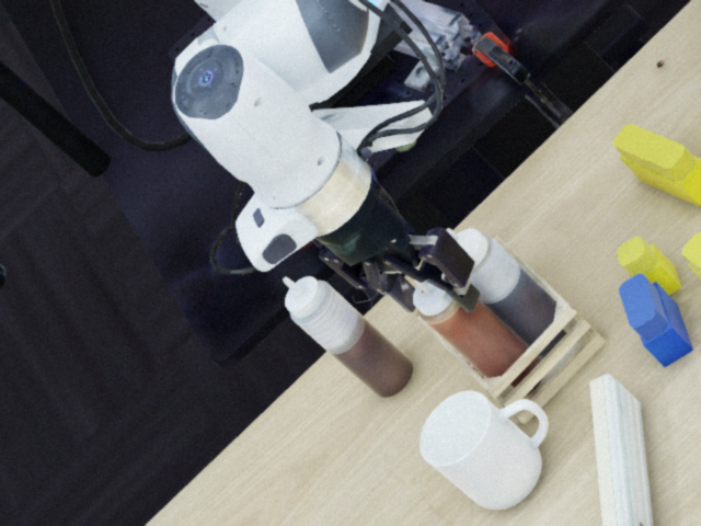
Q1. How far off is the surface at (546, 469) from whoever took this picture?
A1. 2.39 m

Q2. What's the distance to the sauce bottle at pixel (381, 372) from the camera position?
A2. 2.55 m

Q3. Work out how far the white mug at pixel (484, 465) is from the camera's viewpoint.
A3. 2.34 m

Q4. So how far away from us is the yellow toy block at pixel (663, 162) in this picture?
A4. 2.43 m

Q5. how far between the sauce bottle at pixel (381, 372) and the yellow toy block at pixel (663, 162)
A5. 0.35 m

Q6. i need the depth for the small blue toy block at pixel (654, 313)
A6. 2.33 m

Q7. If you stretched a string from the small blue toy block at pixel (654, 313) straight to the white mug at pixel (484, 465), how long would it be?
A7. 0.20 m

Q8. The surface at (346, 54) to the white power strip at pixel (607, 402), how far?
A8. 0.38 m

